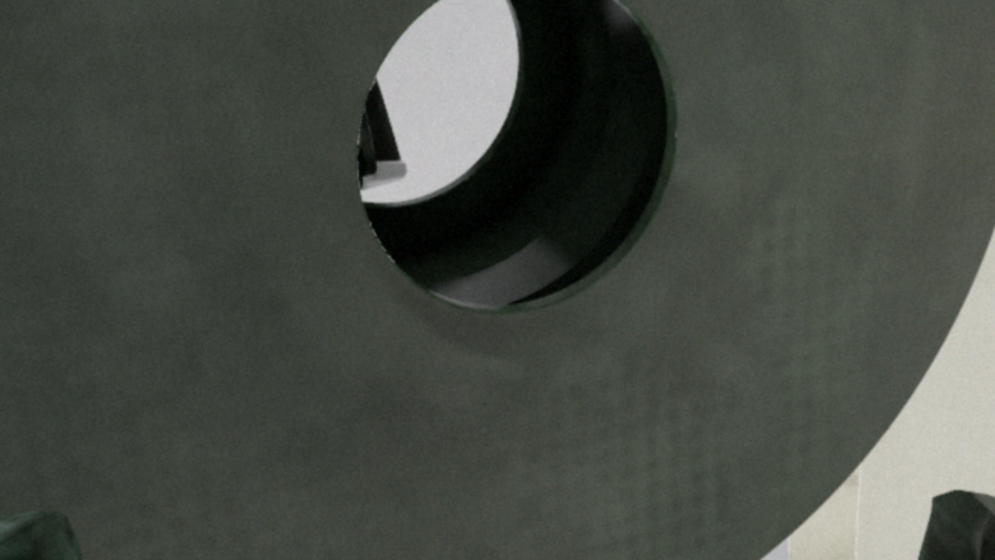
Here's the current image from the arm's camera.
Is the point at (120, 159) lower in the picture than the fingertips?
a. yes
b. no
b. no

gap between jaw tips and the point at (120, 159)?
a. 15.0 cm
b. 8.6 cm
b. 8.6 cm

